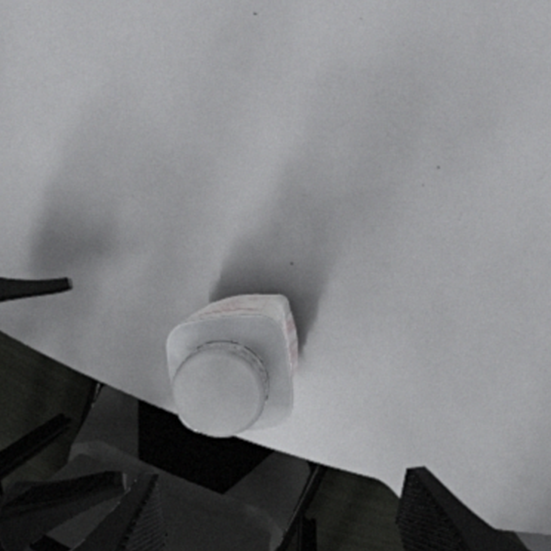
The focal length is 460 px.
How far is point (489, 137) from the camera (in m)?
0.295
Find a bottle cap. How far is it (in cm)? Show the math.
Pixel: (205, 382)
Endpoints: (178, 368), (262, 411)
Span in pixels = sqrt((262 - 178)^2 + (411 - 368)^2) = 94 px
True span ≈ 3.8 cm
Depth = focal length * true span / span in pixels = 460 * 3.8 / 94 = 18.6 cm
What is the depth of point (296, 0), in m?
0.314
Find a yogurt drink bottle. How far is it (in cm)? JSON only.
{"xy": [248, 331], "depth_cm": 20.2}
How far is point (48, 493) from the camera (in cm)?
19.2
